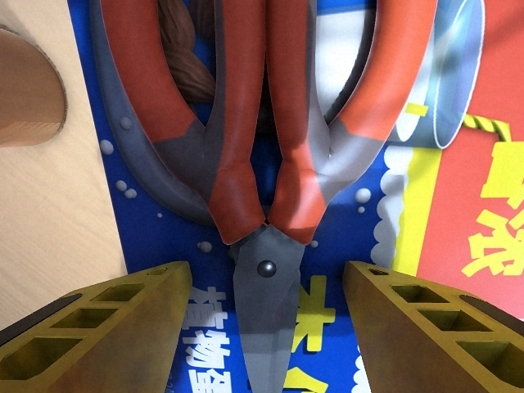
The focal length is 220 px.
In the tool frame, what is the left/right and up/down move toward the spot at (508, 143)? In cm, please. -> 8.5 to the right and 5.2 up
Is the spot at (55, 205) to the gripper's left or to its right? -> left
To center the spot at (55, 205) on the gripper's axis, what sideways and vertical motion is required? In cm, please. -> 23.1 to the left and 4.5 down
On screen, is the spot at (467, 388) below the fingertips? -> yes
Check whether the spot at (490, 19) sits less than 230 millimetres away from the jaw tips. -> yes
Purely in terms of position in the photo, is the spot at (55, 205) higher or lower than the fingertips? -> higher
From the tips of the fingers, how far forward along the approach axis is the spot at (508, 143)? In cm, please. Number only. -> 1.0
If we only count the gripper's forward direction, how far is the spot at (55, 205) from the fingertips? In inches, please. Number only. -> 5.3
